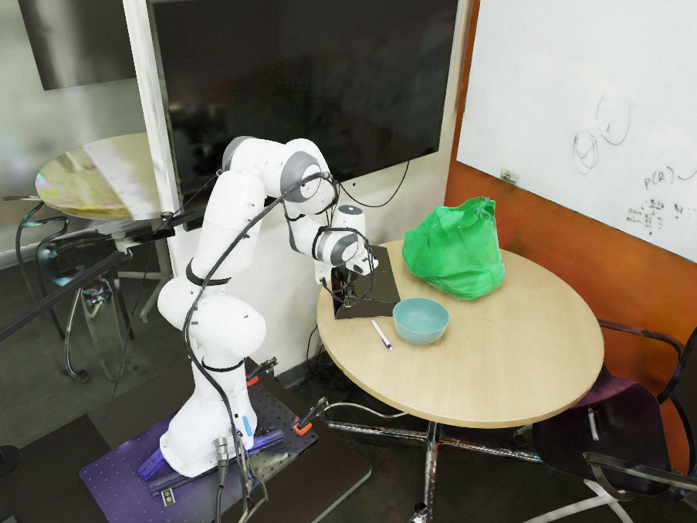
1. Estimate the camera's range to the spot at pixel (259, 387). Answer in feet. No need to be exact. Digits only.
5
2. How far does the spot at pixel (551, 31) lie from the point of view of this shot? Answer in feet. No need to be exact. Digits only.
6
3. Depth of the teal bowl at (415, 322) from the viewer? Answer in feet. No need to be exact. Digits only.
6
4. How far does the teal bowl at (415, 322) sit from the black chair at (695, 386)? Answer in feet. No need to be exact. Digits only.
3
